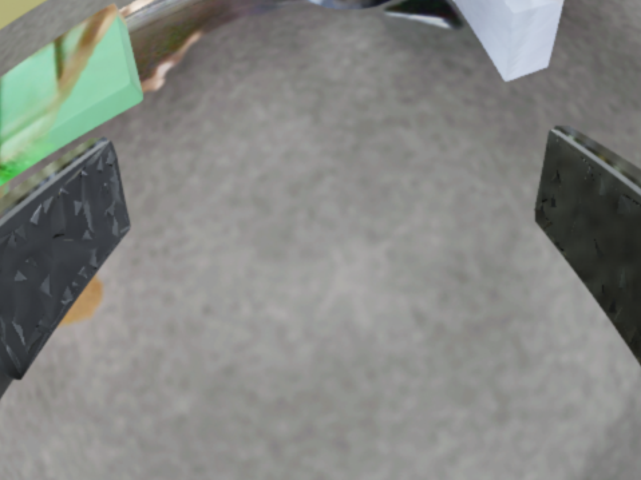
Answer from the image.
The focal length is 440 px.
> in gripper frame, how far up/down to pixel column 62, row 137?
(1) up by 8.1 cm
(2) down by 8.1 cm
(2) down by 8.1 cm
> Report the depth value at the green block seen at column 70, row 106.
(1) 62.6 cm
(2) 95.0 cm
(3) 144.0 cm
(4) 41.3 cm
(4) 41.3 cm
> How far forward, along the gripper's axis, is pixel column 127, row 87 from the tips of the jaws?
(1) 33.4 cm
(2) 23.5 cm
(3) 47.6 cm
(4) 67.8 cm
(1) 33.4 cm
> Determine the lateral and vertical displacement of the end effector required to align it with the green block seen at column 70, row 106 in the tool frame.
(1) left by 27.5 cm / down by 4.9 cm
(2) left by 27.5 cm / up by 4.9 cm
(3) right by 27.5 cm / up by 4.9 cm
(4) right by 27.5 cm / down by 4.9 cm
(1) left by 27.5 cm / down by 4.9 cm
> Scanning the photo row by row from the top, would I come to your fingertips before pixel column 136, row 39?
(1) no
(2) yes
(1) no
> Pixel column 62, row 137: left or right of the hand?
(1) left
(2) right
(1) left
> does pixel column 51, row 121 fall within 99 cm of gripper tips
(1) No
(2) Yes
(2) Yes
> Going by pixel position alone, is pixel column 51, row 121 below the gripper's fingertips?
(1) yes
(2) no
(2) no
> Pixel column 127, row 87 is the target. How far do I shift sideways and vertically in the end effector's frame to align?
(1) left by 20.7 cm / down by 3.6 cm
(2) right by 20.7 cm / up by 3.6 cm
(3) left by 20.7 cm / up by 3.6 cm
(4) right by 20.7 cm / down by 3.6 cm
(1) left by 20.7 cm / down by 3.6 cm
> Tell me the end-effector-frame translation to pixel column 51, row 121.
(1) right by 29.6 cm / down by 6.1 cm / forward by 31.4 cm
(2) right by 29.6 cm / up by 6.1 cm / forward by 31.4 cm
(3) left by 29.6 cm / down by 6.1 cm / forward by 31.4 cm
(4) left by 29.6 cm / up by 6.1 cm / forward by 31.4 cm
(3) left by 29.6 cm / down by 6.1 cm / forward by 31.4 cm
